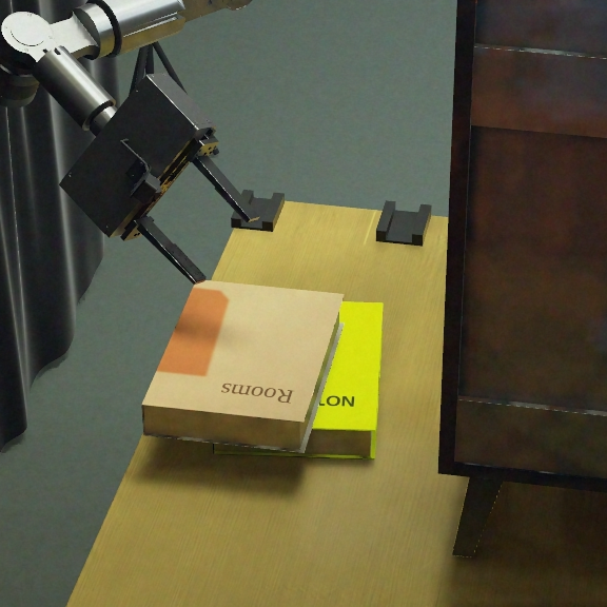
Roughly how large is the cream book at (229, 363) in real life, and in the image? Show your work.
True size ≈ 18.2 cm
Edge pixels: (163, 356), (328, 374)
Apparent size = sqrt((328 - 163)^2 + (374 - 356)^2) = 166 px
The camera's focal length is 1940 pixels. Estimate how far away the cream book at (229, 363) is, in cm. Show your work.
Depth = focal length * true size / apparent size = 1940 * 18.2 / 166 = 212.7 cm
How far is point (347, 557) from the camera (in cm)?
192.4
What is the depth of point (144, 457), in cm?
204.9
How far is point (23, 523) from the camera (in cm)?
310.8
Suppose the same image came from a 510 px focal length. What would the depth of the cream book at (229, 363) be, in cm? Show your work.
Depth = focal length * true size / apparent size = 510 * 18.2 / 166 = 55.9 cm
